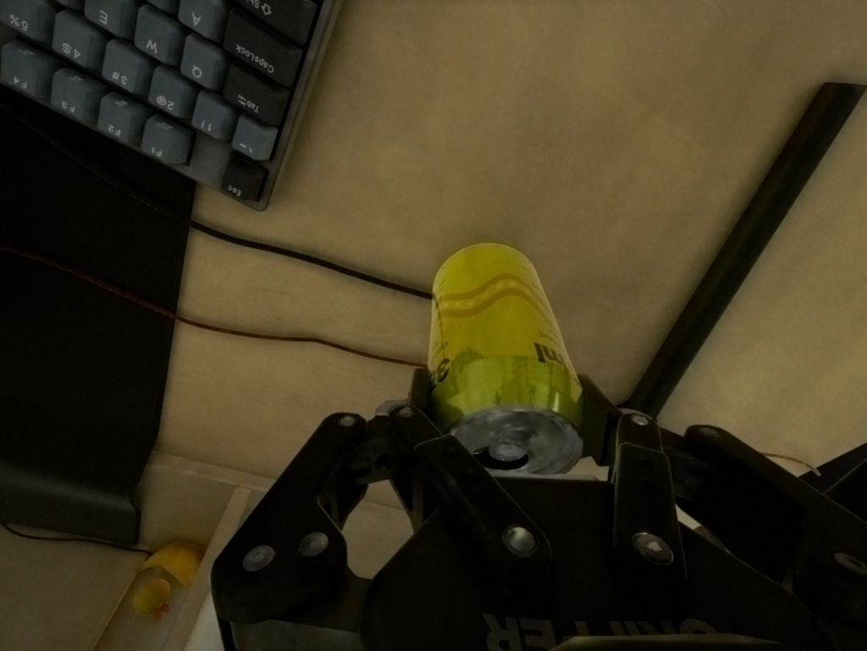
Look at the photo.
**Question:** Identify whether the black monitor stand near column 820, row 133 is left or right of the gripper in the image.
A: left B: right
**Answer:** B

**Question:** Measure the sideways offset of the keyboard cable near column 108, row 177 from the jaws.
A: right by 0.230 m B: left by 0.230 m
**Answer:** B

**Question:** Sideways and up-down adjustment to point the claw at the red mouse cable near column 108, row 287?
A: left by 0.275 m, then up by 0.026 m B: right by 0.275 m, then down by 0.026 m C: left by 0.275 m, then down by 0.026 m D: right by 0.275 m, then up by 0.026 m
**Answer:** A

**Question:** vertical offset, wrist-cam image, gripper line to the keyboard cable near column 108, row 177
A: up by 0.100 m B: down by 0.100 m
**Answer:** A

